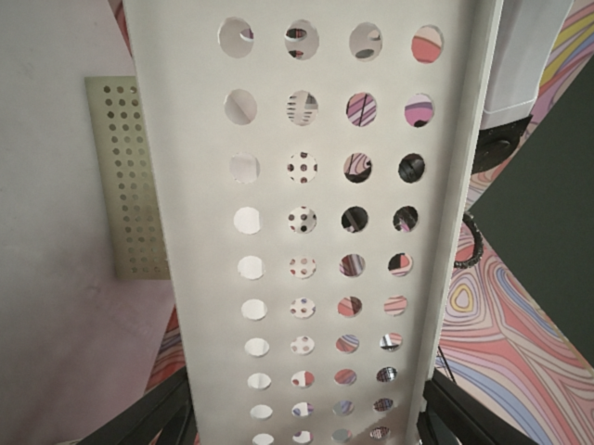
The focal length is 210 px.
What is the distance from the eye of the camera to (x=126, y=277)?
12.62 inches

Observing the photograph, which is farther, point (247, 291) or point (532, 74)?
point (532, 74)

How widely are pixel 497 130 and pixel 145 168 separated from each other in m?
0.419

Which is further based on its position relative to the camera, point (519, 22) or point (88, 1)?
point (88, 1)

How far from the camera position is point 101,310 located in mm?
294

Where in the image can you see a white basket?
(218, 198)

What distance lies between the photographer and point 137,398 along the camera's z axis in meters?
0.357

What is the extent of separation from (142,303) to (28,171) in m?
0.242

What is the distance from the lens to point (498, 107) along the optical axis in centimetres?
19.4

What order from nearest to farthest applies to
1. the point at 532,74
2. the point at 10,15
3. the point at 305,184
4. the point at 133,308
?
1. the point at 305,184
2. the point at 532,74
3. the point at 10,15
4. the point at 133,308

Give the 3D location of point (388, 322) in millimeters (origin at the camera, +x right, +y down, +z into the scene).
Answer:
(32, 34, 70)

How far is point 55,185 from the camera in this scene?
241 millimetres

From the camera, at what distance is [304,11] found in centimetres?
4.9

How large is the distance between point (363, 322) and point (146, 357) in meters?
0.460

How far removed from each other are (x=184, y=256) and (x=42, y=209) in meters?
0.274

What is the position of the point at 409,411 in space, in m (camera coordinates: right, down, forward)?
(0.045, 0.074, 0.080)

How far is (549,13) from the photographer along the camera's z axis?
149mm

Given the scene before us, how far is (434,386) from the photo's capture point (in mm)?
67
